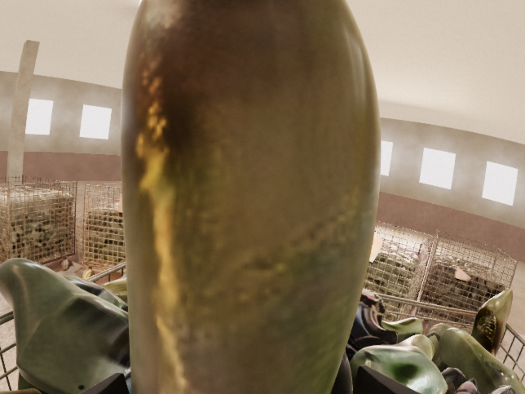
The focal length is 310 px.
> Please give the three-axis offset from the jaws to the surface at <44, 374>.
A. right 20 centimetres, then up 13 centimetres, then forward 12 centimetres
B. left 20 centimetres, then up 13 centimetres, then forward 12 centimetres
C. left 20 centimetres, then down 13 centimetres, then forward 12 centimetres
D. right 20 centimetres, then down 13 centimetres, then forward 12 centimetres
C
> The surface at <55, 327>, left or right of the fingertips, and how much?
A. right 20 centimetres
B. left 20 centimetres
B
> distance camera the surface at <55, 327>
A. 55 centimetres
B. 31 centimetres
B
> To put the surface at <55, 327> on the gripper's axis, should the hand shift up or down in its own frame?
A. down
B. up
A
